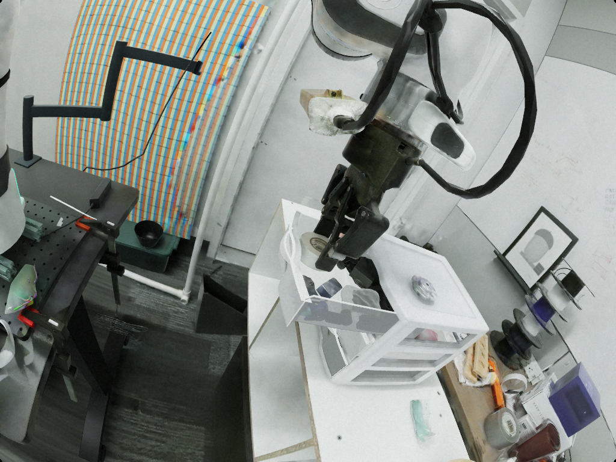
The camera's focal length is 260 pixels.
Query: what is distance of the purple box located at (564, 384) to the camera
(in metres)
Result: Estimated at 0.374 m.
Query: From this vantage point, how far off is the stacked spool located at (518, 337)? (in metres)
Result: Roughly 0.690 m.
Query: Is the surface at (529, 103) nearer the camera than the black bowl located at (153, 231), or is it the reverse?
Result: The surface at (529, 103), it seems.
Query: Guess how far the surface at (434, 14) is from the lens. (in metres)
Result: Roughly 0.099 m.
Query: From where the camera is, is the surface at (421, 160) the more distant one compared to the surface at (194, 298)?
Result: no
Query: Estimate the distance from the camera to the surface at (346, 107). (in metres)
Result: 0.166 m or so.
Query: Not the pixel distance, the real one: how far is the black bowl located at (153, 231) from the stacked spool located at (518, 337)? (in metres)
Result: Straight line: 1.689 m.
